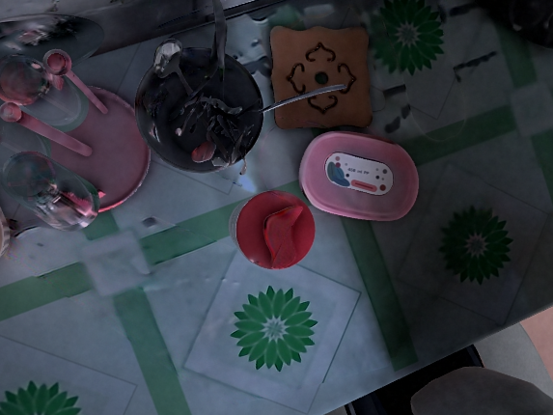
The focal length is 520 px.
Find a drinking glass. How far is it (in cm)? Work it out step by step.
Location: (33, 190)
Opposite edges: (33, 214), (65, 167)
Size in pixels = sqrt((65 - 33)**2 + (214 - 167)**2) = 57 px
Actual size ~ 6.2 cm
Depth = focal length * actual size / size in pixels = 520 * 6.2 / 57 = 56.6 cm
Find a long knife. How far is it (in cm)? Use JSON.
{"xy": [220, 38], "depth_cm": 56.4}
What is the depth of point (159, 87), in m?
0.638
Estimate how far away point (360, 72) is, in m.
0.761
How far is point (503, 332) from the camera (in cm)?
112.0
